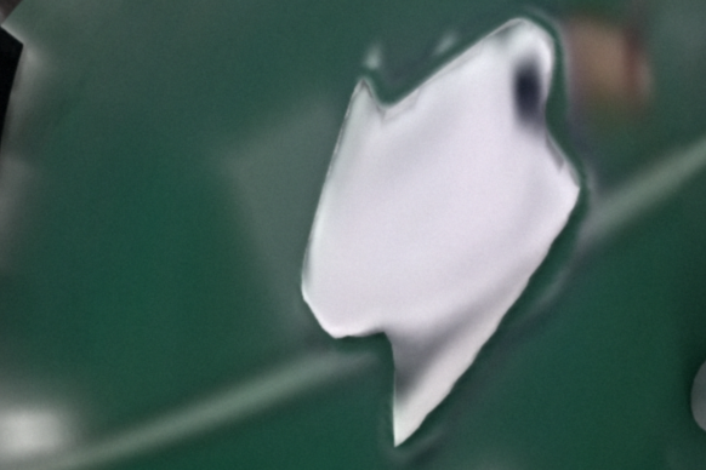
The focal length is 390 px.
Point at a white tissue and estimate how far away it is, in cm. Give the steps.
Pixel: (447, 182)
Opposite edges: (333, 150), (528, 278)
Apparent size = √((528 - 333)² + (278 - 150)²) = 233 px
Actual size ≈ 7.5 cm
Distance from the camera = focal length · actual size / apparent size = 390 · 7.5 / 233 = 12.6 cm
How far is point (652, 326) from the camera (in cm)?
10.6
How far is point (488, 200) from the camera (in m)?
0.115
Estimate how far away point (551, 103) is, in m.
0.129
